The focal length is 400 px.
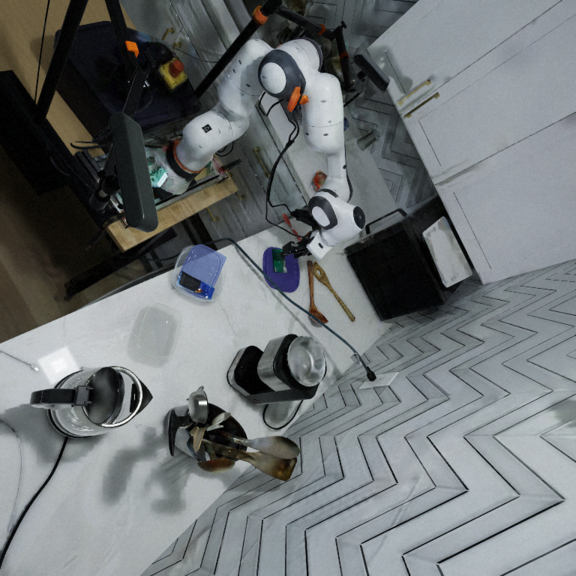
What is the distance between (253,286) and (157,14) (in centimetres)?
148.3

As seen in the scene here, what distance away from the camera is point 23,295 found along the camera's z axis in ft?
5.771

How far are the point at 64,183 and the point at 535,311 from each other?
6.388ft

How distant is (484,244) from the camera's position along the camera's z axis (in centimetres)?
167.1

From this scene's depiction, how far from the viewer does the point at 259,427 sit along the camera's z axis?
1.268 metres

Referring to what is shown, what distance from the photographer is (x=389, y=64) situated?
1.623m

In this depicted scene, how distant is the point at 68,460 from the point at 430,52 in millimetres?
1770

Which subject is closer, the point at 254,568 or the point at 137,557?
the point at 254,568

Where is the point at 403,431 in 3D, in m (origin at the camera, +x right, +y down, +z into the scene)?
(0.281, 0.348, 0.971)

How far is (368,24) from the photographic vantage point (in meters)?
1.924

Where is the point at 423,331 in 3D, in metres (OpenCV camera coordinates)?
(0.529, 0.171, 1.564)

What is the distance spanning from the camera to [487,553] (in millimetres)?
569

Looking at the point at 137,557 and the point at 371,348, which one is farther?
the point at 371,348

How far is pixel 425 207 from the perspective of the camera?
1690mm

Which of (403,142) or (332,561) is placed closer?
(332,561)

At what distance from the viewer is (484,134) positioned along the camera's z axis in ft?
4.974

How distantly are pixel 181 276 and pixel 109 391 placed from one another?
0.510 metres
